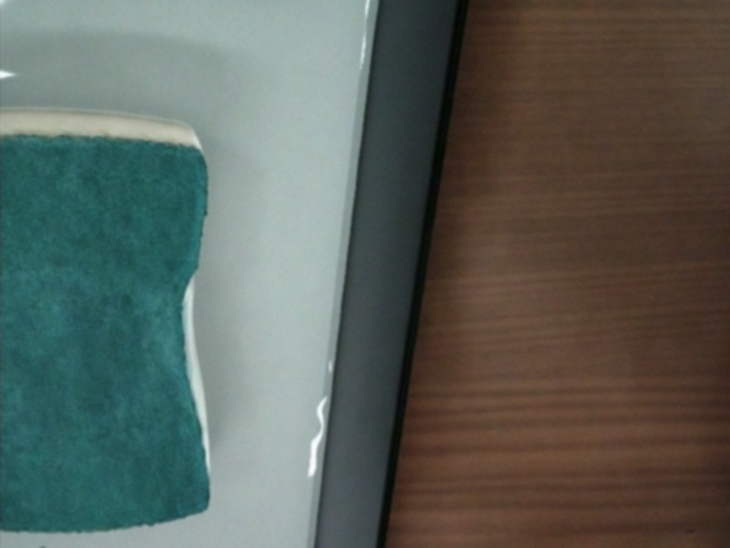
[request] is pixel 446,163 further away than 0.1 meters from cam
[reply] Yes.
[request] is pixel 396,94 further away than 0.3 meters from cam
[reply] No.
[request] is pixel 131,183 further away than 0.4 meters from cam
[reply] No.
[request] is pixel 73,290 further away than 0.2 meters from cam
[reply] No.
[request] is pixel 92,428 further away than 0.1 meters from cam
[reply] Yes.
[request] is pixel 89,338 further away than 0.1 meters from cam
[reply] Yes.
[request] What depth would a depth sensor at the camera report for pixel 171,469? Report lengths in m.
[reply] 0.181
